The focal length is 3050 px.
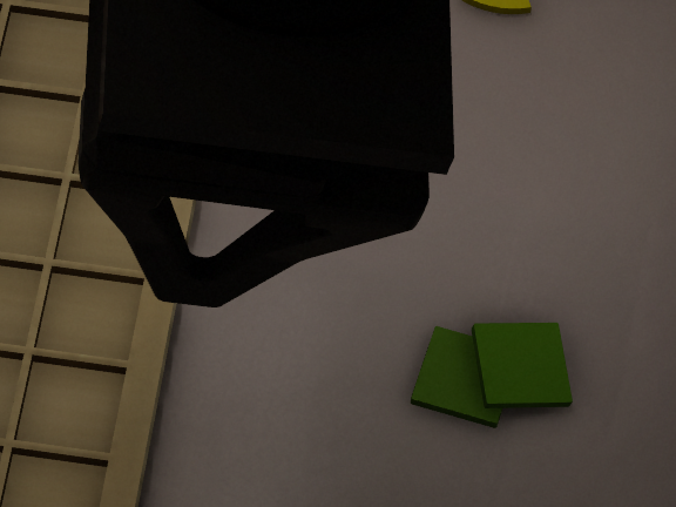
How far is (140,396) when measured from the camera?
32.25 inches

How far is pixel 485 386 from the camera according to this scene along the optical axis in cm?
82.8

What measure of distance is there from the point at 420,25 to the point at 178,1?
46mm

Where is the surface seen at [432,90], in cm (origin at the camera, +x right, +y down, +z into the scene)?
(1.8, -3.0, 56.5)

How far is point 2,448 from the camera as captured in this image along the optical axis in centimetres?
81.0

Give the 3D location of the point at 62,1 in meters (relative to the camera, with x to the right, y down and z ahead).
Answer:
(-0.081, -0.074, 0.893)

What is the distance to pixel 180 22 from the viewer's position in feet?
1.84

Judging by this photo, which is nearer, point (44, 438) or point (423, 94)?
point (423, 94)

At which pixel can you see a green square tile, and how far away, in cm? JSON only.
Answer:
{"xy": [536, 352], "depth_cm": 83.7}

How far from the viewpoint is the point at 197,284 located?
0.64m

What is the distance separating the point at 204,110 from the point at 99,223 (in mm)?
304

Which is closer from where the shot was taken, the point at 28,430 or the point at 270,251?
the point at 270,251

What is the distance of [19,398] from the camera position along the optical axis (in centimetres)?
81.7

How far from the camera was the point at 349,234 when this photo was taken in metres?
0.60

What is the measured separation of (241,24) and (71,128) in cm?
31.1

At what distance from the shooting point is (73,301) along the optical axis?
837 millimetres

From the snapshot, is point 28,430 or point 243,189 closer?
point 243,189

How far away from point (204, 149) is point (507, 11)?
343 mm
